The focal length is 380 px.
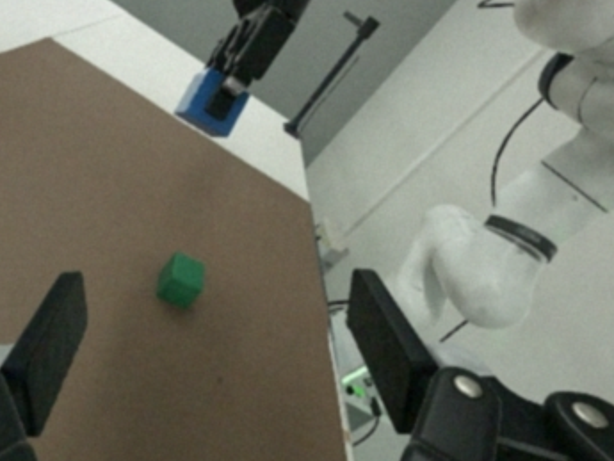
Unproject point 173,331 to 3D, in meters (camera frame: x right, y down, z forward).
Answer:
(-0.187, 0.130, 0.512)

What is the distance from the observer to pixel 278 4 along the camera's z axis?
327 millimetres

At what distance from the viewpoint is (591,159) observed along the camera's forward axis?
640 mm

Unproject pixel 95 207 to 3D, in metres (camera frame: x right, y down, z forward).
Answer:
(-0.335, -0.034, 0.535)

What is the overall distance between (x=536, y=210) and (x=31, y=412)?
71.1cm

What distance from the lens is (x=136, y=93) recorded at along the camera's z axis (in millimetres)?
836

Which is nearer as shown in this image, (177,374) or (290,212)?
(177,374)

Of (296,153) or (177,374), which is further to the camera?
(296,153)

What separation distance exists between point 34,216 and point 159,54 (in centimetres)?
89.4

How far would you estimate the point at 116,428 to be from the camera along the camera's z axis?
395mm

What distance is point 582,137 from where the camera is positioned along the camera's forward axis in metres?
0.647

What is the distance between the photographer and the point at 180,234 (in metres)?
0.638

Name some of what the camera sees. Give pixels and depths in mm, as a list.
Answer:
- green block [182, 283]: 513 mm
- blue block [203, 79]: 317 mm

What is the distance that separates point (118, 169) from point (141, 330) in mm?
303

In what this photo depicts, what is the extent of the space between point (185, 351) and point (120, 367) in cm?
9.4

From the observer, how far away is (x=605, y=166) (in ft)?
2.081

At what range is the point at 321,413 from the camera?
0.614 m

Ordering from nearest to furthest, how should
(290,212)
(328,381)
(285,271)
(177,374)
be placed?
(177,374) → (328,381) → (285,271) → (290,212)
